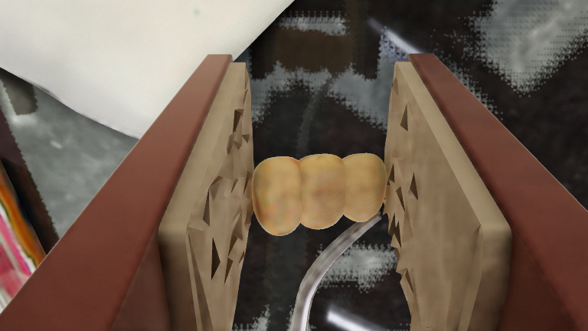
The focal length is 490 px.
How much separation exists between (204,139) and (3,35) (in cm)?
6.1

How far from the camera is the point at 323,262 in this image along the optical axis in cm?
7.6

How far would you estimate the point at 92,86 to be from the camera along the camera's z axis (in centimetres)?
8.9

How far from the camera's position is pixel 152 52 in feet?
0.274

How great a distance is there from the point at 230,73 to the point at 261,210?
1.9 cm

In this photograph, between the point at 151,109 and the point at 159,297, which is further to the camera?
the point at 151,109

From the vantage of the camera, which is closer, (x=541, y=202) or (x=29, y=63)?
(x=541, y=202)

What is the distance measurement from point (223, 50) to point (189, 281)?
0.181ft

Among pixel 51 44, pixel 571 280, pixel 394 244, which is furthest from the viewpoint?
pixel 51 44

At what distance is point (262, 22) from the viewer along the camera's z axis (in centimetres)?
8.0

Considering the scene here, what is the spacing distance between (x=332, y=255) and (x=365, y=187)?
0.013 meters

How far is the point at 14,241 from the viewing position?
110 mm

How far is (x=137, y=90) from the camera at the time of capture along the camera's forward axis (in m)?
0.089

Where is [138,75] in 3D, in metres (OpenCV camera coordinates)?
(-0.028, -0.016, 0.086)

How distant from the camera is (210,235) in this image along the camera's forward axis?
0.041 metres

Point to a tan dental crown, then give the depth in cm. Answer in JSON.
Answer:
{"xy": [308, 202], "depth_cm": 6.8}

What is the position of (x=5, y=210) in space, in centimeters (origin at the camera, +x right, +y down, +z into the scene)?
(-6.3, 1.0, 10.6)

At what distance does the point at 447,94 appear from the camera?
53 millimetres
